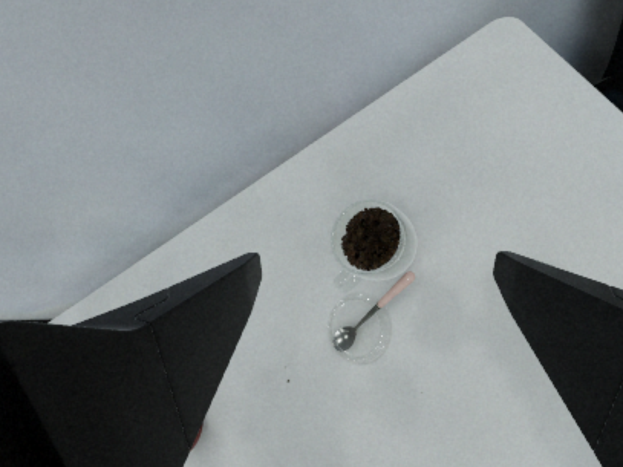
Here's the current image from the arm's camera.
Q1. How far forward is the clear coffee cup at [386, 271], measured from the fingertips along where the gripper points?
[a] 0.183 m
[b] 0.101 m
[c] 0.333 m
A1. [a] 0.183 m

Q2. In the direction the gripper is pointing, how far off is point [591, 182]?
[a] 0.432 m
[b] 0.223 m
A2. [b] 0.223 m

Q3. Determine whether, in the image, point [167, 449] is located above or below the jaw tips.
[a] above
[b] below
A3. [b] below

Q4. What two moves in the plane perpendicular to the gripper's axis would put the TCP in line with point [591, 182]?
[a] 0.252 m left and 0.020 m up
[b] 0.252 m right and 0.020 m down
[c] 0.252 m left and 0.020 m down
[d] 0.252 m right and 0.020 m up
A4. [b] 0.252 m right and 0.020 m down

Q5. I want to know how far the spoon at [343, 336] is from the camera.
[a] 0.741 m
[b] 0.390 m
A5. [b] 0.390 m

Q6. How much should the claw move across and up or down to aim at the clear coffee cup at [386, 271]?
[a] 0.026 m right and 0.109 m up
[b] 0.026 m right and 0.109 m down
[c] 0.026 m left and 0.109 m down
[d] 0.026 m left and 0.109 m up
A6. [b] 0.026 m right and 0.109 m down

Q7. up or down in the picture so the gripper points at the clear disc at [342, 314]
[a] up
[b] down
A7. [b] down

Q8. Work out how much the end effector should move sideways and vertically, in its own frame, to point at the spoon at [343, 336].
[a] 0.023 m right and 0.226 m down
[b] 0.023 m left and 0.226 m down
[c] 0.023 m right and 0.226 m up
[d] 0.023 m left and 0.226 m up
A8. [b] 0.023 m left and 0.226 m down

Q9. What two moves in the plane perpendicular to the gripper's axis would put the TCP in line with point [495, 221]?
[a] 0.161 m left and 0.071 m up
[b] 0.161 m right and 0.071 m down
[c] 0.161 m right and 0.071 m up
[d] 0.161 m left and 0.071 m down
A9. [b] 0.161 m right and 0.071 m down

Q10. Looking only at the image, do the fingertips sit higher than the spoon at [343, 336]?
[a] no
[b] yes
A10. [b] yes

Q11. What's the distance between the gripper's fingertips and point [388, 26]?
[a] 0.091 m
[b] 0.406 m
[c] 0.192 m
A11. [b] 0.406 m

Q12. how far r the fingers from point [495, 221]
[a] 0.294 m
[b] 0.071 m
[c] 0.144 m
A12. [a] 0.294 m

